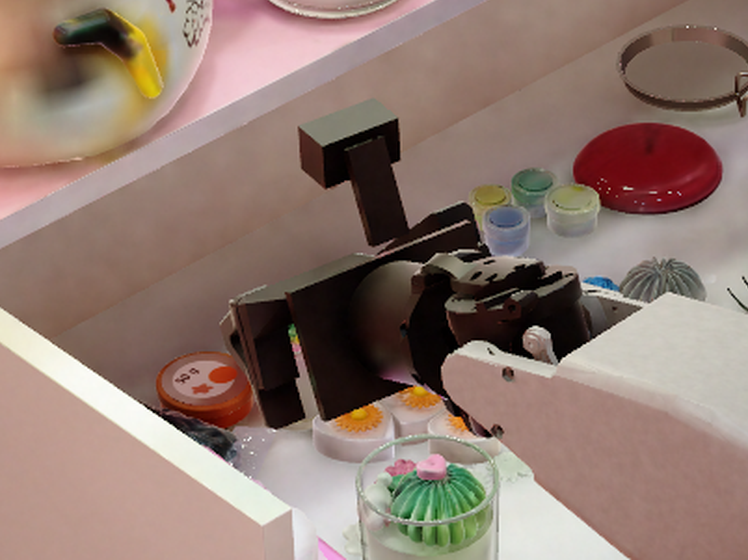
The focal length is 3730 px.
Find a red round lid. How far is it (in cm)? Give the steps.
Position in the image: (657, 157)
Edges: (573, 169), (723, 169)
Size in the image = 723 − 573 = 150 px
True size ≈ 9.8 cm
Distance = focal length × true size ÷ size in the image = 3730 × 9.8 ÷ 150 = 243.7 cm
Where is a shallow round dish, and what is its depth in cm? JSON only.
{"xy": [663, 80], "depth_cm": 253.1}
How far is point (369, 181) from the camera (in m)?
1.743
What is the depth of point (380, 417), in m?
2.206
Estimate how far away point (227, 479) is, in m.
1.778
